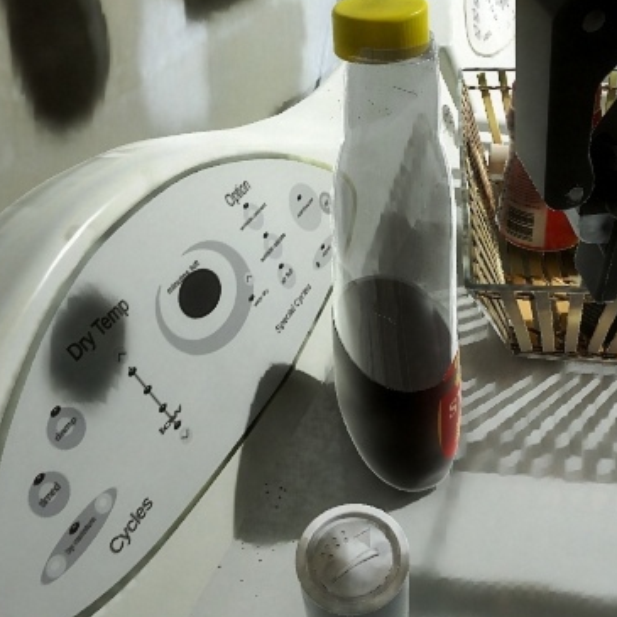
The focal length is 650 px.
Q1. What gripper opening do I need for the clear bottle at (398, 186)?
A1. 5.8 cm.

